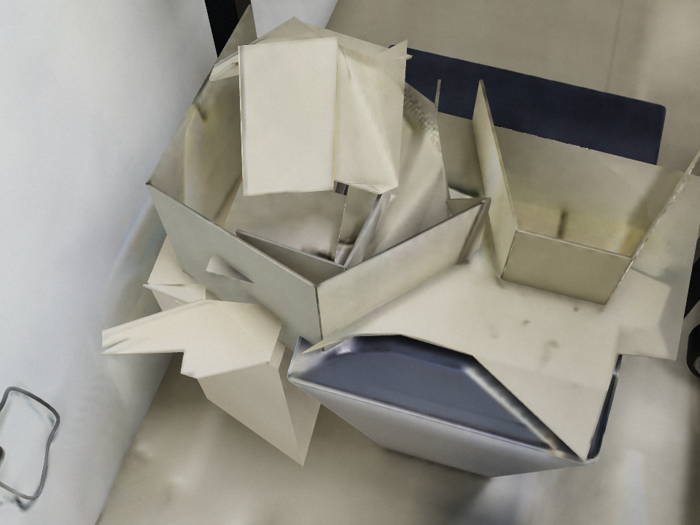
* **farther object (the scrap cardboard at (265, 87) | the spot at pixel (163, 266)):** The spot at pixel (163, 266).
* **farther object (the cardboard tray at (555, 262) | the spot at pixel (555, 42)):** The spot at pixel (555, 42).
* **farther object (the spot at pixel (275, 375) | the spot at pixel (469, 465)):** The spot at pixel (469, 465).
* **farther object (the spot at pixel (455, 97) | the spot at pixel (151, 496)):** The spot at pixel (151, 496).
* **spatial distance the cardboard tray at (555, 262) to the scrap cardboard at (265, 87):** 28.1 cm.
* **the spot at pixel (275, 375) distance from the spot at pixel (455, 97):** 36.4 cm.
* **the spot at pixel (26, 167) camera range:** 66.7 cm.
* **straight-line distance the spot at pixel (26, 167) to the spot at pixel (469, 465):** 61.0 cm.
